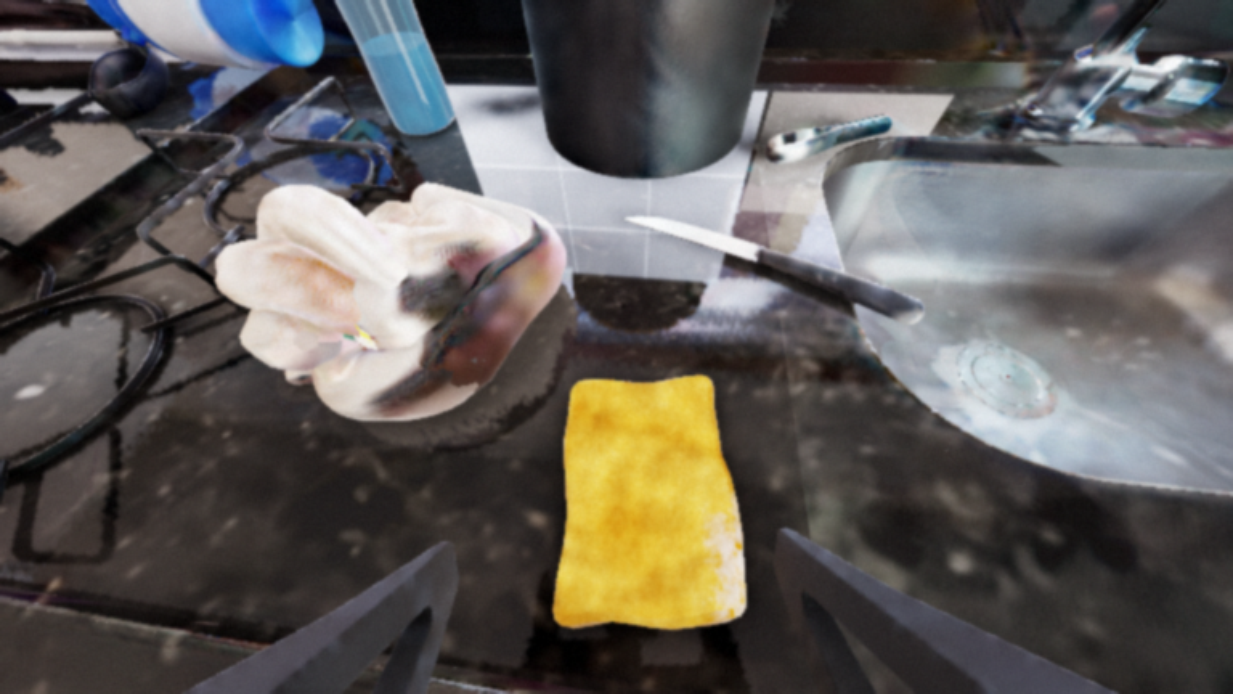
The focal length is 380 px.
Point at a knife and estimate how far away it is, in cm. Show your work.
Position in the image: (906, 312)
Endpoints: (657, 216), (923, 315)
Size in the image = sqrt((923 - 657)^2 + (315 - 216)^2) = 284 px
True size ≈ 17.4 cm
Depth = focal length * true size / size in the image = 380 * 17.4 / 284 = 23.3 cm
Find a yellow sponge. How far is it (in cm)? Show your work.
Position in the image: (647, 487)
Endpoints: (567, 502), (736, 502)
Size in the image = 736 - 567 = 169 px
True size ≈ 7.1 cm
Depth = focal length * true size / size in the image = 380 * 7.1 / 169 = 16.0 cm
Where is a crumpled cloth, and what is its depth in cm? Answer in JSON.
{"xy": [437, 261], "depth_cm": 16.7}
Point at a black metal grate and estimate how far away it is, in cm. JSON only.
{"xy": [31, 309], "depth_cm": 19.6}
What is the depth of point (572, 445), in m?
0.171
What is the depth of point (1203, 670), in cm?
13.5
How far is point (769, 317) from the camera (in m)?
0.229
